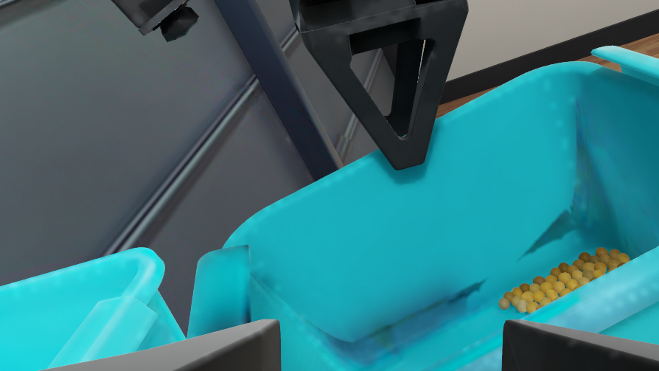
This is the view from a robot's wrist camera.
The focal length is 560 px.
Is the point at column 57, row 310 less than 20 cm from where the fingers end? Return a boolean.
False
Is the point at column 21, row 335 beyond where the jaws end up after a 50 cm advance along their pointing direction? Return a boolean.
False
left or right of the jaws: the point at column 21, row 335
Left.
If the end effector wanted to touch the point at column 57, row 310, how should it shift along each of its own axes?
Left by 17.6 cm, down by 10.1 cm, forward by 23.4 cm.
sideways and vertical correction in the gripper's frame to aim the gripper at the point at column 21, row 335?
Left by 20.7 cm, down by 12.4 cm.
